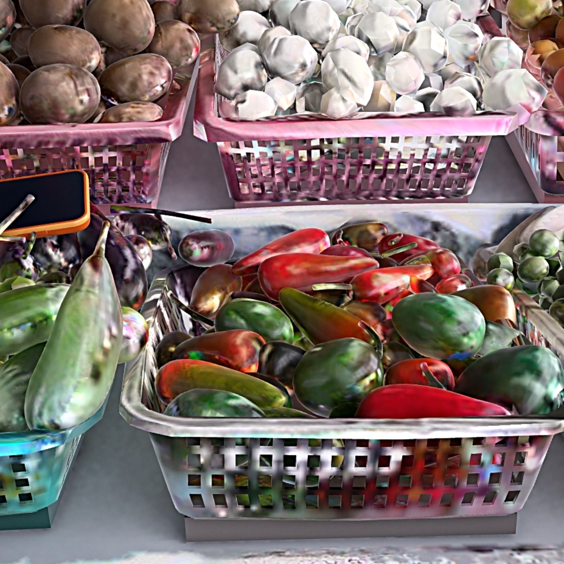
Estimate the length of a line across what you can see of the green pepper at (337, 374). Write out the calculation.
True span ≈ 6.1 cm
Edges: (295, 394), (378, 355)
Apparent span = sqrt((378 - 295)^2 + (394 - 355)^2) = 92 px
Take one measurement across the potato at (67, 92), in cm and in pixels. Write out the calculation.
True span ≈ 7.1 cm
Edges: (19, 94), (100, 92)
Apparent span = sqrt((100 - 19)^2 + (94 - 92)^2) = 81 px
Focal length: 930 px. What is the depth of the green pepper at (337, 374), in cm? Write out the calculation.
Depth = focal length * true span / apparent span = 930 * 6.1 / 92 = 61.7 cm
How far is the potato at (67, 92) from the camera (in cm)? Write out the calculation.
Depth = focal length * true span / apparent span = 930 * 7.1 / 81 = 81.5 cm
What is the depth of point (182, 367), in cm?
60.6
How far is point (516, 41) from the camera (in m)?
1.025
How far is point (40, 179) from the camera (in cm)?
74.5
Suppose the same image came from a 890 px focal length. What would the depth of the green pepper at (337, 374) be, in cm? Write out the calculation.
Depth = focal length * true span / apparent span = 890 * 6.1 / 92 = 59.0 cm
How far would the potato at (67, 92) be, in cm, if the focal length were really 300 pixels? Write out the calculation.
Depth = focal length * true span / apparent span = 300 * 7.1 / 81 = 26.3 cm
